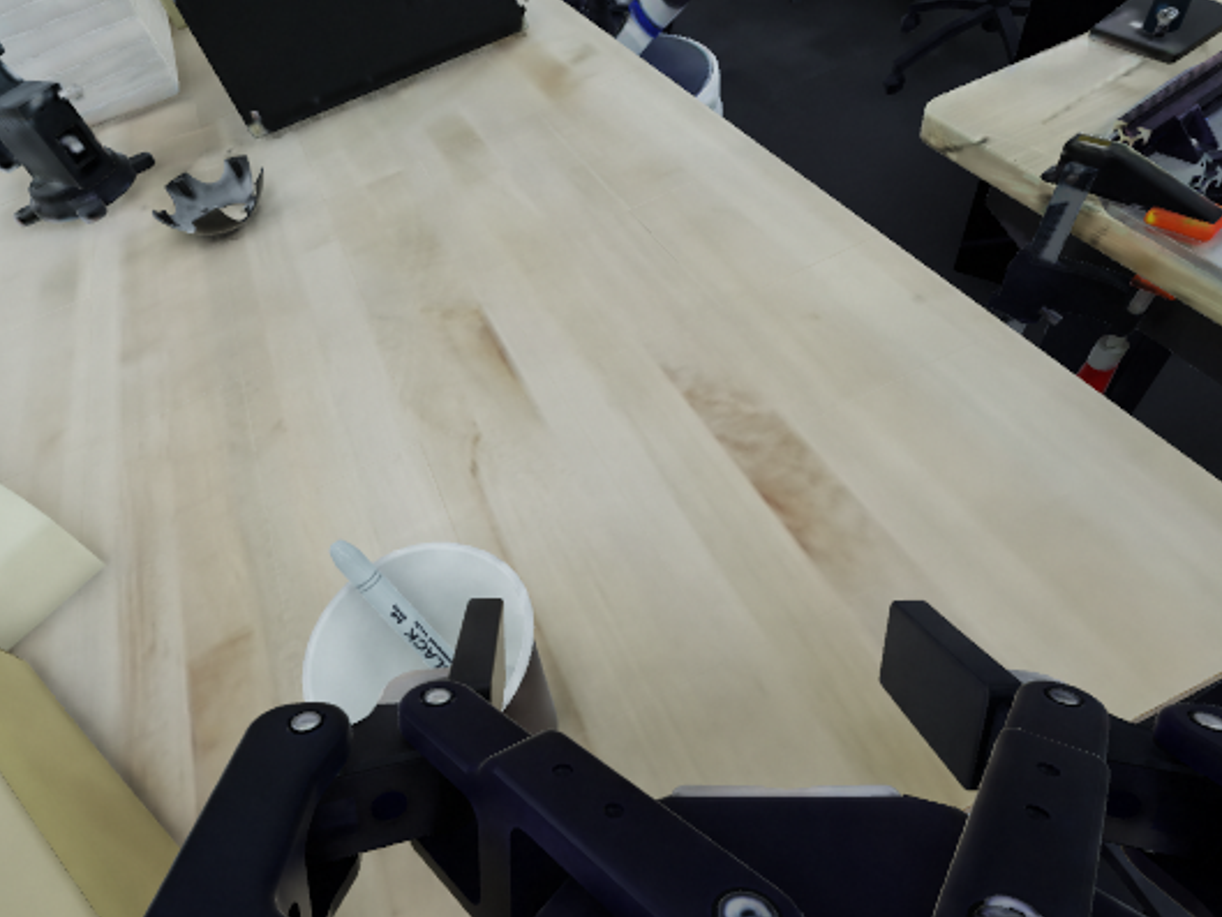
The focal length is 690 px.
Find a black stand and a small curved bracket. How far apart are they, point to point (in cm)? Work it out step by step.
Black stand: at (8, 125), depth ≈ 71.5 cm
Small curved bracket: at (209, 204), depth ≈ 70.9 cm
Offset in the image plane ≈ 22.9 cm
Depth offset = 71.5 - 70.9 = 0.6 cm
Distance = √(offset in the image plane² + depth offset²) = √(22.9² + 0.6²) = 22.9 cm
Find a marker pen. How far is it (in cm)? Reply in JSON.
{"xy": [349, 557], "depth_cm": 26.1}
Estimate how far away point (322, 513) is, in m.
0.445
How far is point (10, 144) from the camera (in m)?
0.745
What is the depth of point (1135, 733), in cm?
10.9
